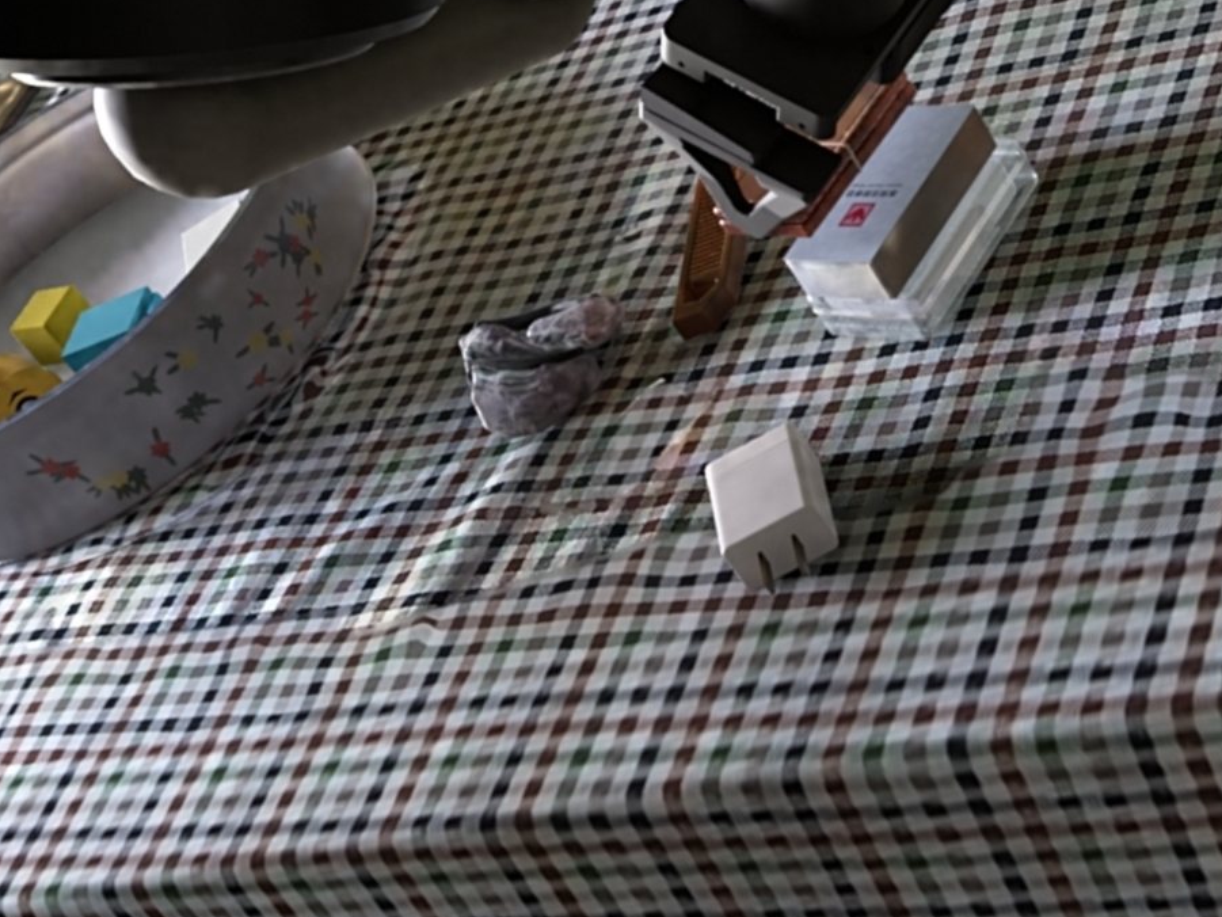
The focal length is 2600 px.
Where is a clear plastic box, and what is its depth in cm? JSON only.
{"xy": [902, 315], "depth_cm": 91.8}
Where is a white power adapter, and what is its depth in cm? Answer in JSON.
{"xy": [769, 475], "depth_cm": 88.0}
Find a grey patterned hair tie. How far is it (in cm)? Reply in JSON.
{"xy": [544, 358], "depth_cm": 100.1}
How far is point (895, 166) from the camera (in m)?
0.94
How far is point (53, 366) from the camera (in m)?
1.24
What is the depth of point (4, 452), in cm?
109.4
